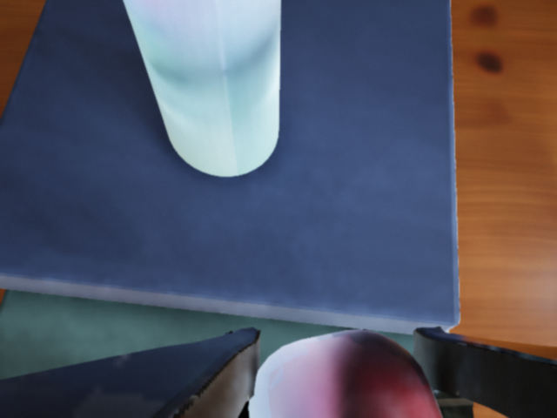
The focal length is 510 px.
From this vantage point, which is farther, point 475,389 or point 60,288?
point 60,288

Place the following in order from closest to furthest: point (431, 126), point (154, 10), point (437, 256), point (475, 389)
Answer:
point (475, 389), point (154, 10), point (437, 256), point (431, 126)

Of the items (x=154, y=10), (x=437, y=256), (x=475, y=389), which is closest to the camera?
(x=475, y=389)

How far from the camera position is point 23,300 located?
0.619 feet

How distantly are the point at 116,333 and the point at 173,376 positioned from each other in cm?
15.6

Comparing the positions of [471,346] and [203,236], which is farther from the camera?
[203,236]

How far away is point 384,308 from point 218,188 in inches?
2.71

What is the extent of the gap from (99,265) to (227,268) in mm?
42

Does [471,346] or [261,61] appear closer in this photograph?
[471,346]

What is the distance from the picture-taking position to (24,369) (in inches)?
7.05

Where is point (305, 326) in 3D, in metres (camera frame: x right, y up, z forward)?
(0.010, -0.043, 0.186)

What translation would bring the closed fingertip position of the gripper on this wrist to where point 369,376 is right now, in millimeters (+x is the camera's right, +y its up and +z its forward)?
(2, 5, -24)

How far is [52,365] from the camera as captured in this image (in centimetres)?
18.0

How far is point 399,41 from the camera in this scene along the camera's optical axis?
206 millimetres

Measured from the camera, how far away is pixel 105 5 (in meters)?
0.212

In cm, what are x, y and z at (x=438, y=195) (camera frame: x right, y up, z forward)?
(5.6, 0.5, 17.9)

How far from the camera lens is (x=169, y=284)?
166 millimetres

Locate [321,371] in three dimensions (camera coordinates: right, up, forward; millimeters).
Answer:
(6, -23, 74)

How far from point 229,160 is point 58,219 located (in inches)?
2.45

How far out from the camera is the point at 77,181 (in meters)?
0.180

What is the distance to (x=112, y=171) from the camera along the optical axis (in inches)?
7.16

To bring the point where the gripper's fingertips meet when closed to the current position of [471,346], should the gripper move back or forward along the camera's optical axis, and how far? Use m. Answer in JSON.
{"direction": "back", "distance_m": 0.028}

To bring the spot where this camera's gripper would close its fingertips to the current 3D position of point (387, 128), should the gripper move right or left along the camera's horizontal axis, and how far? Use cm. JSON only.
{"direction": "right", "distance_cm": 2.9}

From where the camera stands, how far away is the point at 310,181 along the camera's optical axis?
0.181 metres

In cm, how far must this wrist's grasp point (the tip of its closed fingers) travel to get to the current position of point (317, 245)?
7.6

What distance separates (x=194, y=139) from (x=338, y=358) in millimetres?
99

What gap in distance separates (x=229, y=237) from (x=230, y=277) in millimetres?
14
